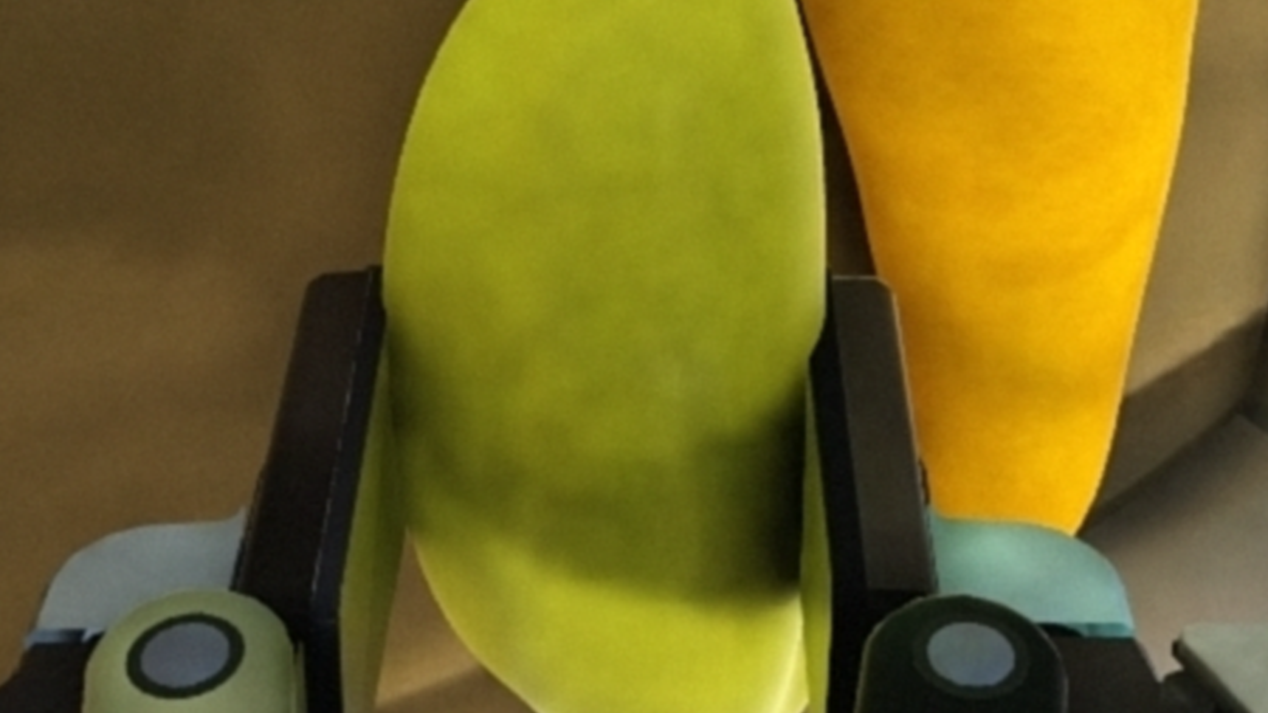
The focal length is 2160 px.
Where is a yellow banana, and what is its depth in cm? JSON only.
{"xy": [657, 590], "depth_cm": 15.5}
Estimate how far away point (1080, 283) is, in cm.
20.7
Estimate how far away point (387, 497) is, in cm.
16.0
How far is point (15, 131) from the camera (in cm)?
17.7
